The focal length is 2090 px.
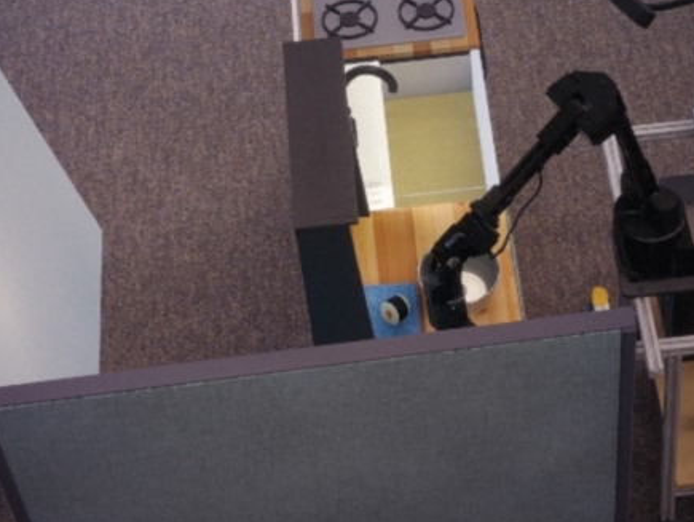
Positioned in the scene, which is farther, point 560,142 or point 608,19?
point 608,19

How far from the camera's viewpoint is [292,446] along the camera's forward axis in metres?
2.735

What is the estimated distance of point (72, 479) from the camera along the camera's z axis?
274.9cm

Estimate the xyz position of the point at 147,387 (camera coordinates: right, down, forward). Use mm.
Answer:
(-248, 157, 2603)

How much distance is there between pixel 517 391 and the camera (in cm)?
268.5

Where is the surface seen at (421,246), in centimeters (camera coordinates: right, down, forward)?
(10.9, -2.1, 303.9)

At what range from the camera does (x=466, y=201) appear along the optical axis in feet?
10.134

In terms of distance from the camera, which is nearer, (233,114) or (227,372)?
(227,372)

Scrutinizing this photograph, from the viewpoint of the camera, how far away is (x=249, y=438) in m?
2.711

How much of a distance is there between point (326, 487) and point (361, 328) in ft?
0.760

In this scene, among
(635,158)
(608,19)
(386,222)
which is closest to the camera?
(635,158)

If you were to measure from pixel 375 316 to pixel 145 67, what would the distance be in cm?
132.5

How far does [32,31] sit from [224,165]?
575mm

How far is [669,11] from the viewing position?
407.9cm

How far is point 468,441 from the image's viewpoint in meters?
2.766

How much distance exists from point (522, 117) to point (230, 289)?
66.0cm

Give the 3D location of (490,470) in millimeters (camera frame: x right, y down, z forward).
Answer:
(194, 282, 2828)

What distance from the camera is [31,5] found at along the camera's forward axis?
426.1 cm

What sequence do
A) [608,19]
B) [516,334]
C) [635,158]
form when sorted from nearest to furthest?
[516,334] < [635,158] < [608,19]

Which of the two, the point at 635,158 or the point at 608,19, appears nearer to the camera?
the point at 635,158

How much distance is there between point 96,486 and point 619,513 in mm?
740

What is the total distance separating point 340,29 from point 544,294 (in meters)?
0.627

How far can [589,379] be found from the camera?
8.784 ft
